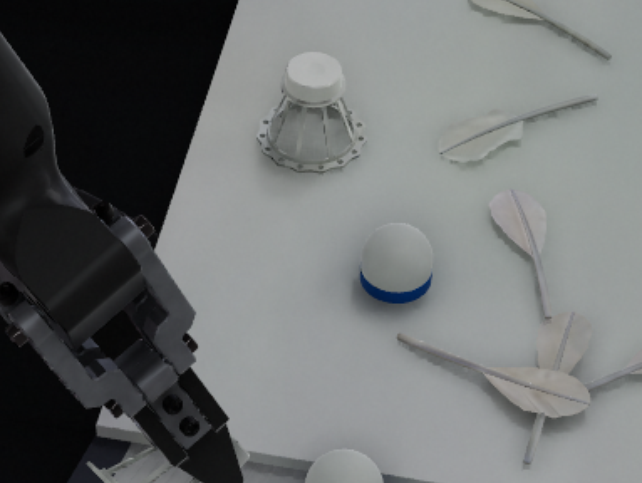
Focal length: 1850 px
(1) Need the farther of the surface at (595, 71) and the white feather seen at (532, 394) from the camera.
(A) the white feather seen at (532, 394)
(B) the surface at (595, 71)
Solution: B
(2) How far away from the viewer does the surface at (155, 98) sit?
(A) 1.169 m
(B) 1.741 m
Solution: A
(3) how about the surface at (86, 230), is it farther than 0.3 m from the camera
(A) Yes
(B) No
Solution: A
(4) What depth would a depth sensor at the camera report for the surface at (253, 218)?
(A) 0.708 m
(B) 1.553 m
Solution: A
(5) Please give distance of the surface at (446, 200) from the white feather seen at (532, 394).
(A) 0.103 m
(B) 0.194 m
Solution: A
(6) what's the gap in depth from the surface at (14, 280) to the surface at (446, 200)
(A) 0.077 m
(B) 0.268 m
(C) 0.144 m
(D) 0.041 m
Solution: B
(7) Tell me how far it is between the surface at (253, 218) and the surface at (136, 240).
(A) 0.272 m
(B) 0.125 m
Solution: A
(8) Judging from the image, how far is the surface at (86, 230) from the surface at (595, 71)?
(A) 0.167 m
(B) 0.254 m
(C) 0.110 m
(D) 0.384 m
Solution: D
